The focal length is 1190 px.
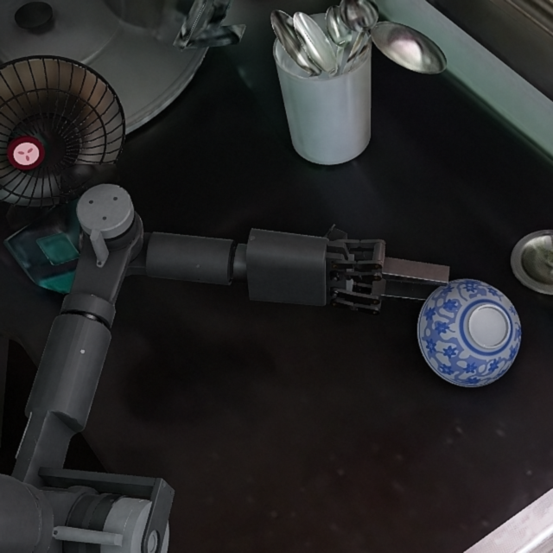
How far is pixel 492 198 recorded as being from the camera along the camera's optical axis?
54.36 inches

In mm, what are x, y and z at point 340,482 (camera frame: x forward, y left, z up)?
(1182, -63, -205)

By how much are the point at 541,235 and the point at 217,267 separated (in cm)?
37.1

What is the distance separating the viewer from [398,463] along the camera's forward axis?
1.19 metres

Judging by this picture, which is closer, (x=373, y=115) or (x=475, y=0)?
(x=475, y=0)

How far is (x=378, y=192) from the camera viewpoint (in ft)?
4.61

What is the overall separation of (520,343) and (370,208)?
0.819 ft

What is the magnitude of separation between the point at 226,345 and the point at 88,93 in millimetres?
318

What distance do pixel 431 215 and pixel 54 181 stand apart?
446mm

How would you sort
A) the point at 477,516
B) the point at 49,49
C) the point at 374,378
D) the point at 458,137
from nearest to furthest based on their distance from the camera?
the point at 477,516
the point at 374,378
the point at 458,137
the point at 49,49

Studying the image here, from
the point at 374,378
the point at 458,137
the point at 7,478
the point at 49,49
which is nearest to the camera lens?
the point at 7,478

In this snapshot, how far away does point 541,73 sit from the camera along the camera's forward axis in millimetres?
1229

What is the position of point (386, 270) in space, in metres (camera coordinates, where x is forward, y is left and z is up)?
(1.214, -0.112, 0.007)

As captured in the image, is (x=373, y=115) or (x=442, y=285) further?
(x=373, y=115)

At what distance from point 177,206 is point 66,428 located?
0.38m

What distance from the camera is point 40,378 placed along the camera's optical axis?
3.724 ft

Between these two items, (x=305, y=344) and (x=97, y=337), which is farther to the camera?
(x=305, y=344)

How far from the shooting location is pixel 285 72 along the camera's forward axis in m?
1.33

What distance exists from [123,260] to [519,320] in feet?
1.40

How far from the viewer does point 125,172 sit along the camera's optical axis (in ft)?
4.82

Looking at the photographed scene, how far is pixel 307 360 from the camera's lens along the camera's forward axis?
1273 mm

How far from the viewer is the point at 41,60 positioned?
1127mm

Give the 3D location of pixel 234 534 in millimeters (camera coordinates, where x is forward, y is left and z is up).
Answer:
(1160, 41, -251)
